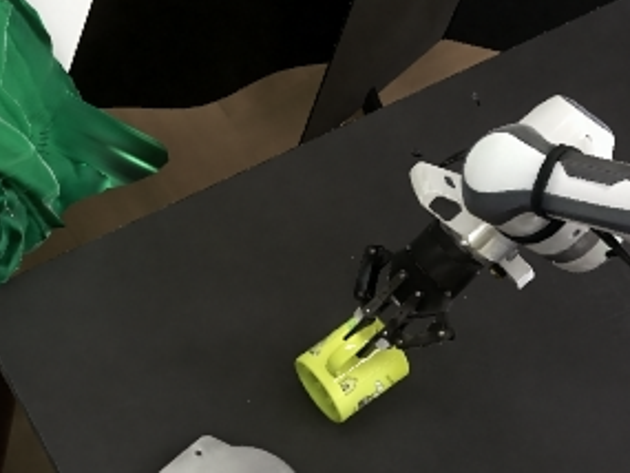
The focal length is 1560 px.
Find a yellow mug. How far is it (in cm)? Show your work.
Position in the image: (348, 376)
Endpoints: (329, 336), (373, 397)
Span in the image = √((373 − 329)² + (397 − 336)²) = 75 px
True span ≈ 8.1 cm
Depth = focal length × true span / span in the image = 1560 × 8.1 / 75 = 168.5 cm
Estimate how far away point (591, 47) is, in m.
2.089
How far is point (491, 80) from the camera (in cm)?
203.2
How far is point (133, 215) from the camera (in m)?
2.696
